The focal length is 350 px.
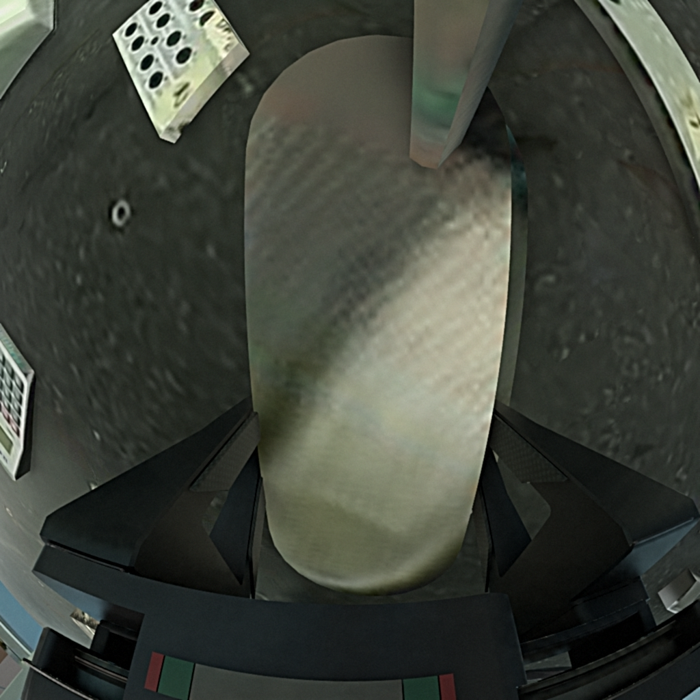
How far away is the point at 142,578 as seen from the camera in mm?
33

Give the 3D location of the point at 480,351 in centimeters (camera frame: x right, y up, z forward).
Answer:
(3.0, 0.0, 7.8)

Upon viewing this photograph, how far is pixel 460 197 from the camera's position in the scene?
0.07 meters

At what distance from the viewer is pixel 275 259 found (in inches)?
3.15

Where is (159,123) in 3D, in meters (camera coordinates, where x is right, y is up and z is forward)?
(-0.085, 0.101, 0.119)

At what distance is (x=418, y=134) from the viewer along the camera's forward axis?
54mm

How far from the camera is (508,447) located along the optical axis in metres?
0.08

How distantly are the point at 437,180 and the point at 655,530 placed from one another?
0.08 m

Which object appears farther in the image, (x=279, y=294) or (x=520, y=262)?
(x=520, y=262)

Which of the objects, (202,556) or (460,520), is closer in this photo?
(202,556)

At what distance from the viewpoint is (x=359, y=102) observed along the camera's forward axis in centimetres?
6.7

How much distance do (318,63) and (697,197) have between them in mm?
164

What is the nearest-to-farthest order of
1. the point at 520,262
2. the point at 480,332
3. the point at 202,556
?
the point at 202,556 → the point at 480,332 → the point at 520,262

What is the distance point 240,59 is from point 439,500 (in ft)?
0.62

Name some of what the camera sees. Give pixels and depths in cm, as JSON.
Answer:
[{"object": "stand", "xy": [402, 126], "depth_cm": 6.7}]

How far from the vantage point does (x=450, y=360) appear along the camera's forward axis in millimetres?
80

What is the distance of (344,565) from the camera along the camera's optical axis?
0.10 metres
